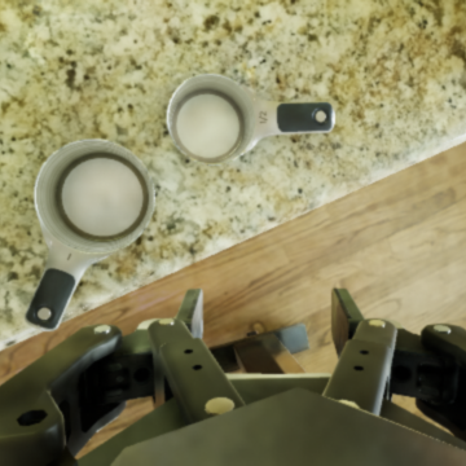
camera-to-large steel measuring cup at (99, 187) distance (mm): 386
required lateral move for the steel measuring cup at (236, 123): left
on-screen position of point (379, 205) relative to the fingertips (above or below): above
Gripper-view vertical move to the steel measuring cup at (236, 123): up
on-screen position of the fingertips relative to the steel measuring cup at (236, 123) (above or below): below
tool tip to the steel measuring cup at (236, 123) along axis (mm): 231
